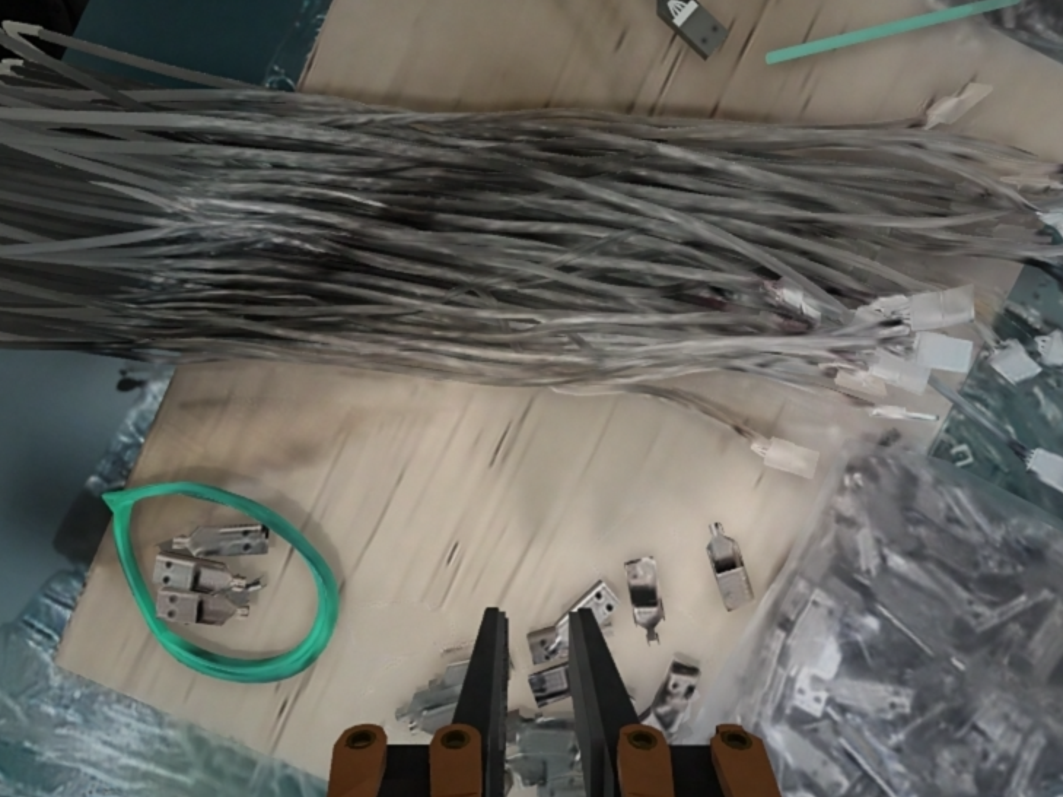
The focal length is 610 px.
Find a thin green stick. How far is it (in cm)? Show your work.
Position in the image: (779, 56)
Endpoints: (765, 58), (972, 8)
Size in pixels = √((972 − 765)² + (58 − 8)²) = 213 px
Real size ≈ 8.1 cm
Depth = focal length × real size / size in pixels = 610 × 8.1 / 213 = 23.2 cm
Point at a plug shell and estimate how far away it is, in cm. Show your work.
Position in the image: (640, 572)
Endpoints: (639, 559), (653, 640)
Size in pixels = √((653 − 639)² + (640 − 559)²) = 82 px
Real size ≈ 3.5 cm
Depth = focal length × real size / size in pixels = 610 × 3.5 / 82 = 26.0 cm
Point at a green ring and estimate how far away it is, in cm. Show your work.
Position in the image: (325, 619)
Endpoints: (204, 484), (256, 683)
Size in pixels = √((256 − 204)² + (683 − 484)²) = 206 px
Real size ≈ 8.4 cm
Depth = focal length × real size / size in pixels = 610 × 8.4 / 206 = 24.9 cm
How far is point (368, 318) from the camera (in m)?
0.239
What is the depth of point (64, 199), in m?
0.223
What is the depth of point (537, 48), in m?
0.240
